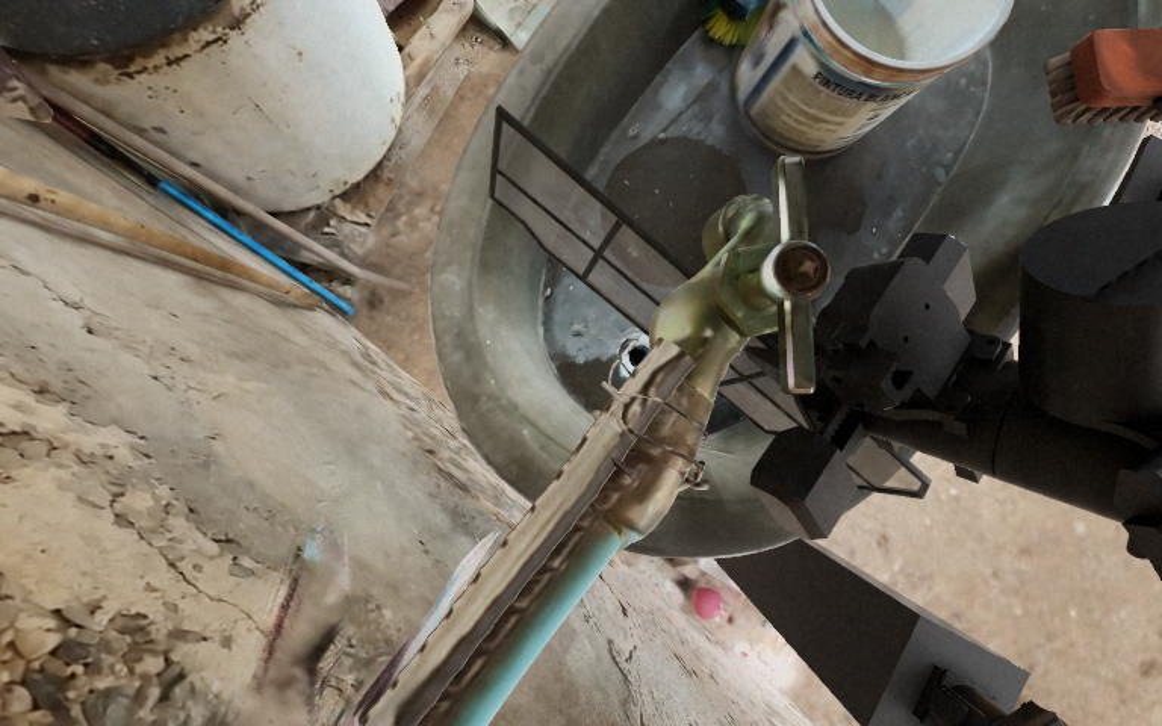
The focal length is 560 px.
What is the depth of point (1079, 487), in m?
0.227
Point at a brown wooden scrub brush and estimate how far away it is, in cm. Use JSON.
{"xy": [1126, 61], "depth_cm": 41.8}
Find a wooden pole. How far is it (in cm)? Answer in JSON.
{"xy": [31, 197], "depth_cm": 46.3}
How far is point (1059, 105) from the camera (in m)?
0.449
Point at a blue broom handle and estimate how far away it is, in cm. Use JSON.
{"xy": [235, 233], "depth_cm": 102.5}
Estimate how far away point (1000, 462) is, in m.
0.248
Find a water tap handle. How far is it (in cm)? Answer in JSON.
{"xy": [787, 289], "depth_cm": 11.4}
